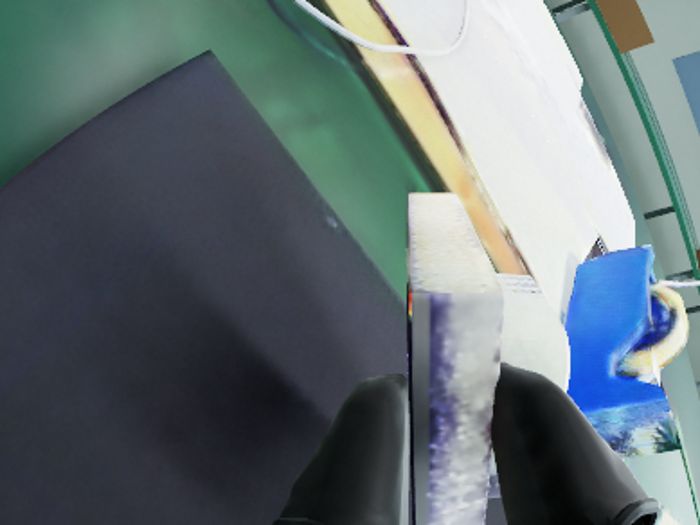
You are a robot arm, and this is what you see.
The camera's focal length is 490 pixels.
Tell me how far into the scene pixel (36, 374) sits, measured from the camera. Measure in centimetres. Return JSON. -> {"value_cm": 11.7}
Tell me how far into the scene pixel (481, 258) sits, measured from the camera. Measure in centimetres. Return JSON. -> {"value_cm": 9.5}
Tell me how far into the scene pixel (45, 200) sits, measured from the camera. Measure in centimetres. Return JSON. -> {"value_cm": 13.1}
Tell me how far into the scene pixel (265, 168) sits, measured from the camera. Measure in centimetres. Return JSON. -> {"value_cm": 20.0}
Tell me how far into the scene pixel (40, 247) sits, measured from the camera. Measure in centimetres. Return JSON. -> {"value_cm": 12.7}
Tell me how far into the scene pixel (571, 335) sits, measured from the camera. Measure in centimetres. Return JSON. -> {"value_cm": 41.4}
